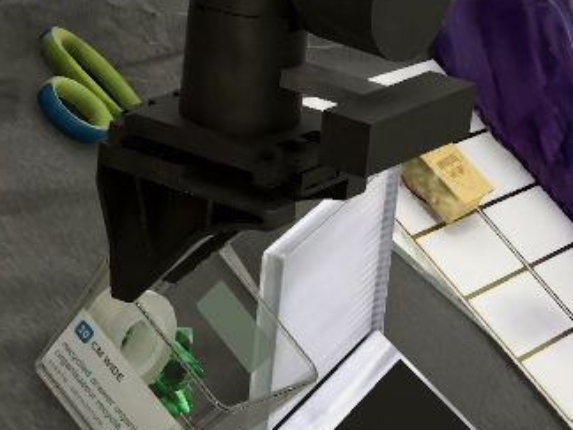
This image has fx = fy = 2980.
Tell me how far into the scene the point at column 492, row 253 sits, measured from the camera. I need it in cm. No need to be exact. Reply in plain English. Answer: Its depth is about 192 cm.
Tell me if the clear plastic box seen at column 112, row 377 is farther away than the purple umbrella seen at column 520, row 96. Reply YES or NO. Answer: NO.
Ranking the point at column 416, row 16 and the point at column 499, row 360 by distance from the camera, which comes out farther? Reply in plain English. Answer: My answer is the point at column 499, row 360.
Estimate depth: the point at column 135, row 418. I need it in cm. No need to be exact. Reply in plain English. Answer: Somewhere near 146 cm.
Estimate the distance from the camera to the point at column 55, row 45. I need it in cm. No need to be exact. Reply in plain English. Answer: Its depth is about 171 cm.
What's the distance to the point at column 75, row 191 from the camera position (cm)? No need to be exact. Reply in plain English. Answer: About 164 cm.
